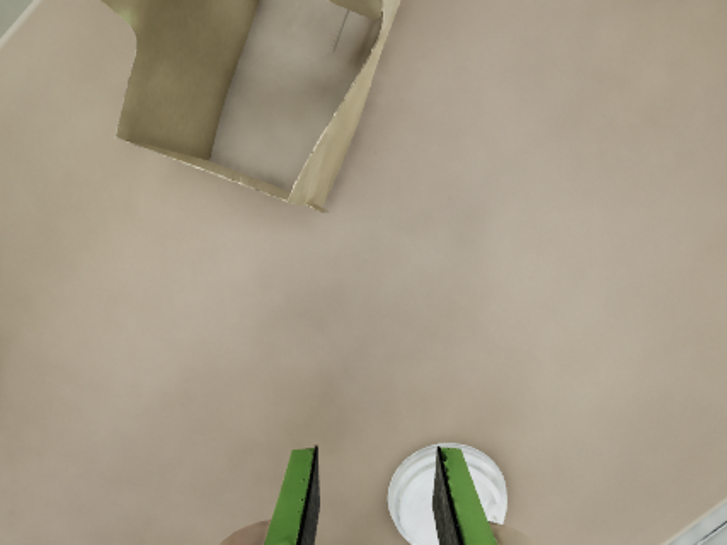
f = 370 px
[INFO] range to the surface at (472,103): 0.244 m.
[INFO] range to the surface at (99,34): 0.239 m.
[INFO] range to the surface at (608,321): 0.266 m.
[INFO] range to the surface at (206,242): 0.259 m.
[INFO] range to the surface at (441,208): 0.255 m.
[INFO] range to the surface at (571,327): 0.267 m.
